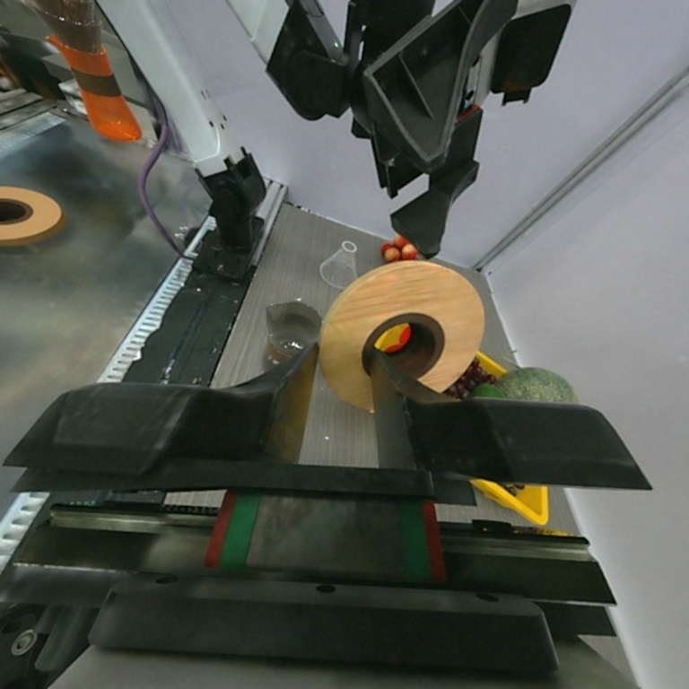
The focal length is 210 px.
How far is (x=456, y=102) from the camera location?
126mm

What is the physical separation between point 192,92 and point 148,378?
36.4 centimetres

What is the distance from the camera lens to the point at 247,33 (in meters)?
0.200

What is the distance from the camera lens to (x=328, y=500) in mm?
28

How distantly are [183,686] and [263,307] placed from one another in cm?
43.2

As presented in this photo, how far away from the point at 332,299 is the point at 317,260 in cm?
12.1

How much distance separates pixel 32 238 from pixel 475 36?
0.582 meters

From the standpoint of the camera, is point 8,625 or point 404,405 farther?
point 8,625

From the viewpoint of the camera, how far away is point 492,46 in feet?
0.546

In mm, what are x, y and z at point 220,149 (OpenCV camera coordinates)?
(-169, -266, 283)

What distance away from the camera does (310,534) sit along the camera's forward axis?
1.02 inches

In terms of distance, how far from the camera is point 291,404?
3.46 inches

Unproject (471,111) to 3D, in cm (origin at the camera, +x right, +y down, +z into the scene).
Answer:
(11.6, -21.2, 18.9)

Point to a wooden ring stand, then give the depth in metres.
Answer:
(456, 311), 0.138 metres

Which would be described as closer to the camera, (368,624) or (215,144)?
(368,624)

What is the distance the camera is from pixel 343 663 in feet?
0.069

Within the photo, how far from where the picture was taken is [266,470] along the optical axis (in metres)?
0.029

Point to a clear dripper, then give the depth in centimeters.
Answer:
(345, 266), 46.8 centimeters

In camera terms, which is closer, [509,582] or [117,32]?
[509,582]
